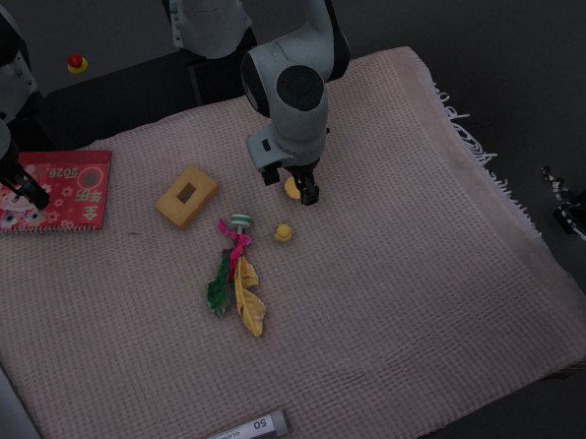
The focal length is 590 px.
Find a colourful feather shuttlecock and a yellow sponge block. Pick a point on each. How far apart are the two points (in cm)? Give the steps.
Colourful feather shuttlecock: pixel (245, 302), depth ≈ 104.7 cm
Yellow sponge block: pixel (187, 211), depth ≈ 112.6 cm
Offset across the image ≈ 19.3 cm
Depth offset = 112.6 − 104.7 = 7.9 cm
Distance = √(offset across the image² + depth offset²) = √(19.3² + 7.9²) = 20.9 cm
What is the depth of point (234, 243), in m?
1.105
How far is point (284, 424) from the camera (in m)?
0.939
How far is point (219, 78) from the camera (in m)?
1.386
